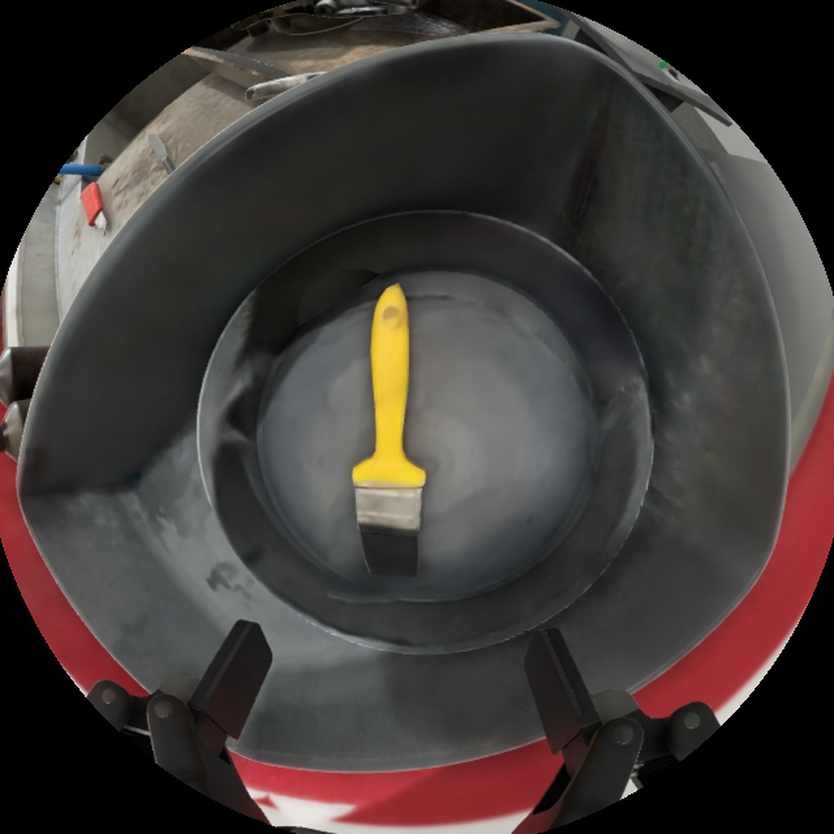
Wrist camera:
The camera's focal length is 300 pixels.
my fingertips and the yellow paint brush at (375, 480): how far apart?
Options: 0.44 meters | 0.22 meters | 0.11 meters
0.11 meters
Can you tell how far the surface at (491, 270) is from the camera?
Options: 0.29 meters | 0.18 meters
0.18 meters
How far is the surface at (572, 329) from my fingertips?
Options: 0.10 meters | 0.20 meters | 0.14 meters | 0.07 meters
0.20 meters
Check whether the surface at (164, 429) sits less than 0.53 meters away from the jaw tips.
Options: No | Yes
Yes
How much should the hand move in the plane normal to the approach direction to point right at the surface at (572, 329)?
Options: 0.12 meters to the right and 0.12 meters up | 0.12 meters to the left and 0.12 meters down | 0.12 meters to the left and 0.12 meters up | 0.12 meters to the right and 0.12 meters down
0.12 meters to the right and 0.12 meters up
